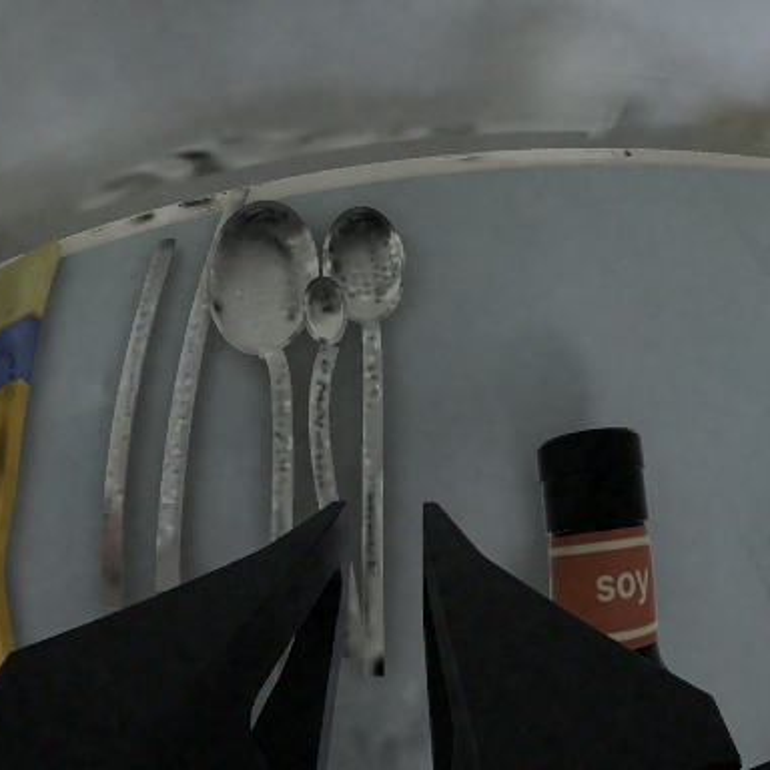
- lateral move to align with the metal spoon located at (363,231): left: 14 millimetres
- the surface at (31,301) side-to-side offset from the jaws: left: 156 millimetres
- camera-to-metal spoon located at (363,231) distance: 180 millimetres
- gripper advance to level with the surface at (31,301): 75 millimetres
- Hand cam up/down from the gripper axis for the metal spoon located at (363,231): up
